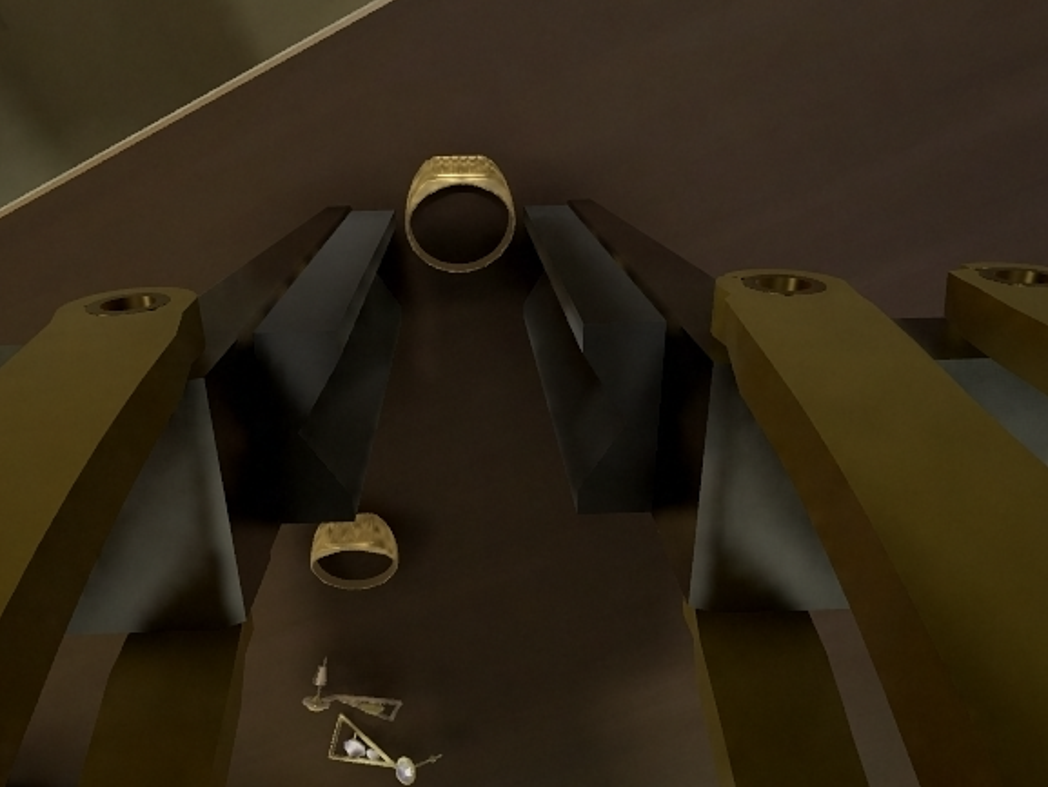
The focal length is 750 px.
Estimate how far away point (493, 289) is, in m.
0.14
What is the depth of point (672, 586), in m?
0.18
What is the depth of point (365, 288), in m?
0.09
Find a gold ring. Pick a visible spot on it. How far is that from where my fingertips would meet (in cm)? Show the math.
Where the fingertips would meet: at (461, 266), depth: about 13.2 cm
Gold ring: at (440, 166), depth: about 12.5 cm
Ahead = object depth - fingertip depth = 12.5 - 13.2 = -0.7 cm
Right of the fingertips: about -0.3 cm
Down from the fingertips: about -1.6 cm
Straight-line distance = sqrt(ahead^2 + right^2 + down^2) = sqrt((-0.7)^2 + (-0.3)^2 + (-1.6)^2) = 1.8 cm
